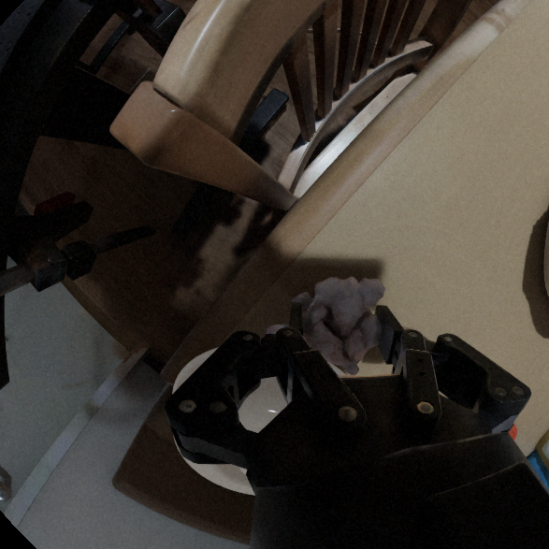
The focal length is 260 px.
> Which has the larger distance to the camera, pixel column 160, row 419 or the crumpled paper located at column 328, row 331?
Pixel column 160, row 419
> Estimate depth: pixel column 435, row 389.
About 2.8 inches
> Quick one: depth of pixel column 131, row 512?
About 19.7 inches
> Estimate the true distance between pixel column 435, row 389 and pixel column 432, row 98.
About 8.2 inches
